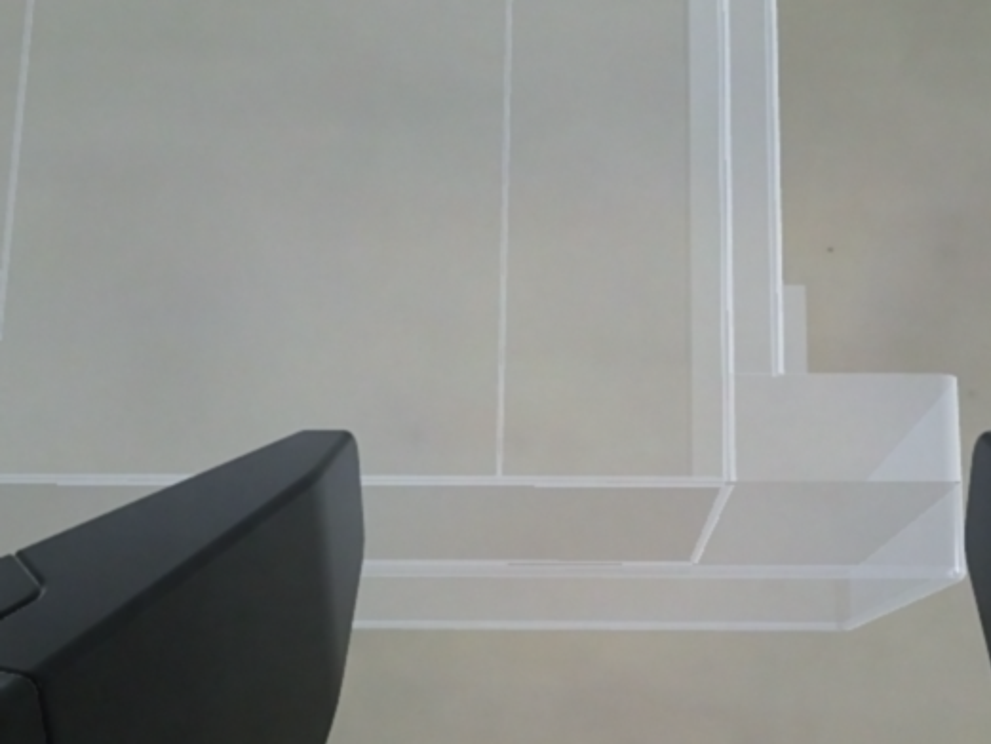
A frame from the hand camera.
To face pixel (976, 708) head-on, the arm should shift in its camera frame down.
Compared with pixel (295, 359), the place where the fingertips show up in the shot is lower.
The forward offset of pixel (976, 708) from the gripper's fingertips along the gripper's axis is 19.1 cm.
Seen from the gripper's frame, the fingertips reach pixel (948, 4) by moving 8.6 cm to the right, 0.4 cm up and 29.8 cm forward.
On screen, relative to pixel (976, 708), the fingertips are higher.
